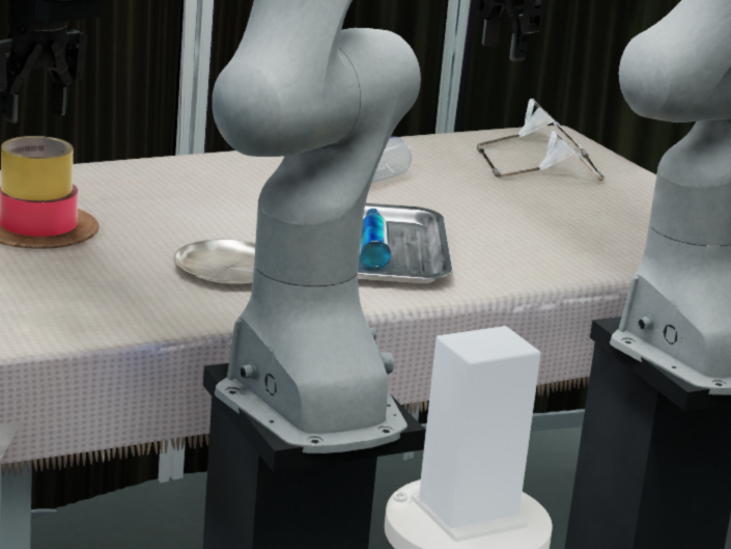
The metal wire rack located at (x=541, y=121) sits 2.88 meters from the camera.
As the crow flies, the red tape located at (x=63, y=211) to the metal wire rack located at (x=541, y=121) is 0.89 meters.
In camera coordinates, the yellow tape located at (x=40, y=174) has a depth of 2.30 meters.
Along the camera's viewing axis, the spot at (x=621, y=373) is 2.16 meters out.
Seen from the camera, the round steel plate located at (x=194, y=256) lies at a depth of 2.31 meters.
